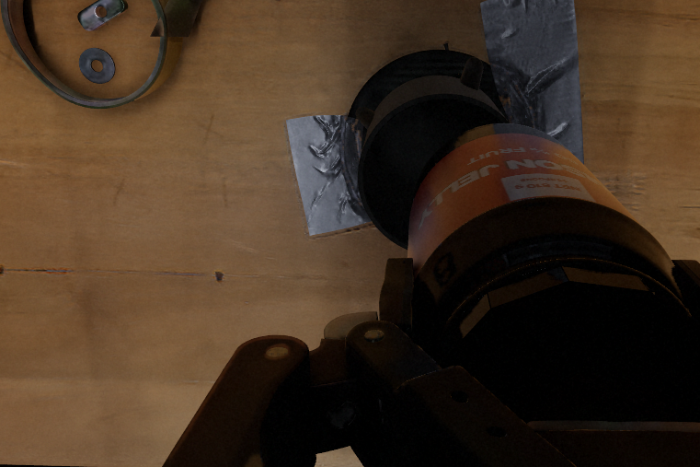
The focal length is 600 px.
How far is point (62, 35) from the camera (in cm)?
32.4
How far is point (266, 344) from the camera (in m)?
0.116
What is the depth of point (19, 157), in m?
0.346
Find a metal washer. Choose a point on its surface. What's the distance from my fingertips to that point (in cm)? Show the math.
Where the fingertips would meet: at (531, 283), depth ~ 17.2 cm
Metal washer: at (107, 67), depth ~ 32.7 cm
Forward = object depth - fingertip depth = 32.7 - 17.2 = 15.5 cm
Right of the fingertips ~ -20.1 cm
Down from the fingertips ~ -9.8 cm
Total distance = sqrt(forward**2 + right**2 + down**2) = sqrt(15.5**2 + (-20.1)**2 + (-9.8)**2) = 27.2 cm
